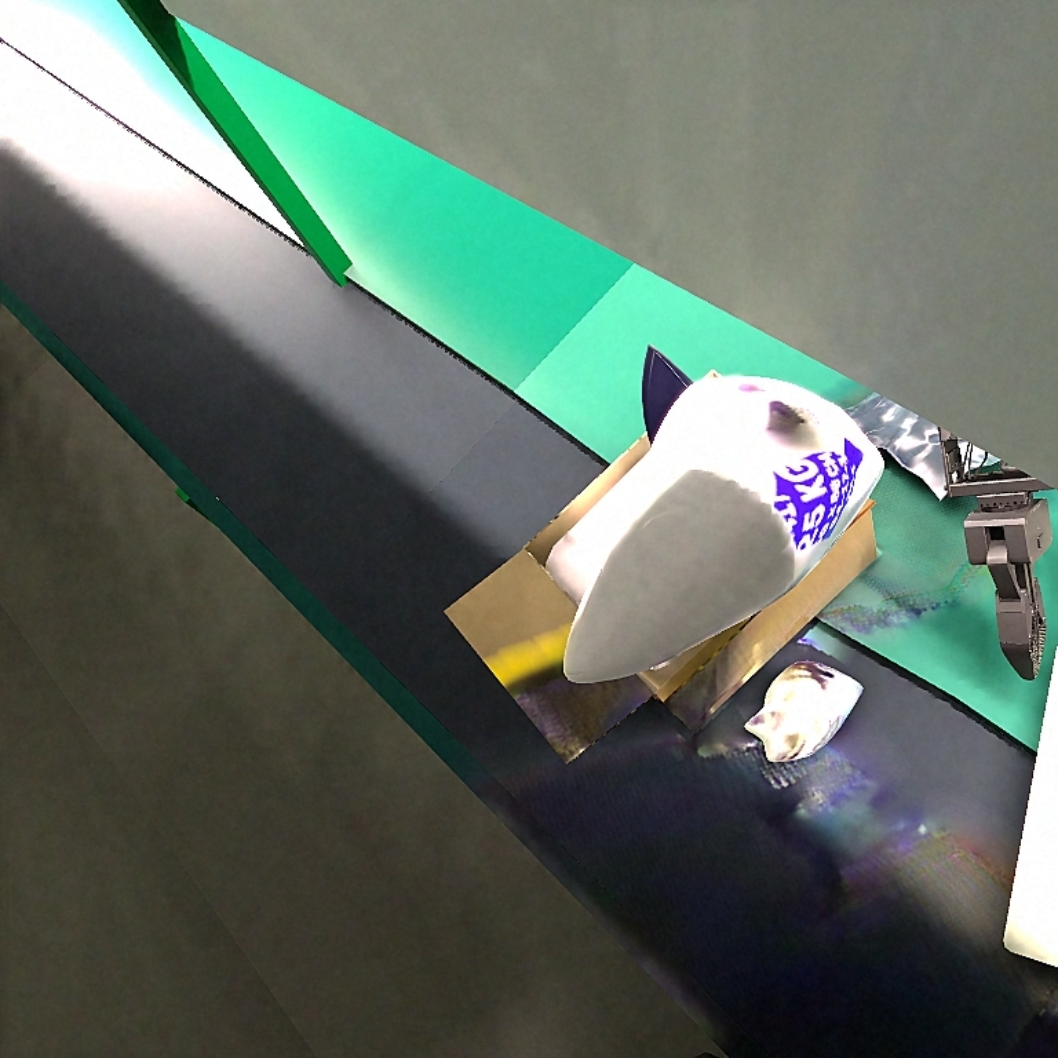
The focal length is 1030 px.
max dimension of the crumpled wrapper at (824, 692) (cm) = 12.0
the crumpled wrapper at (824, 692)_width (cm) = 8.4
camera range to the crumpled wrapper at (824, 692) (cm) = 109.6
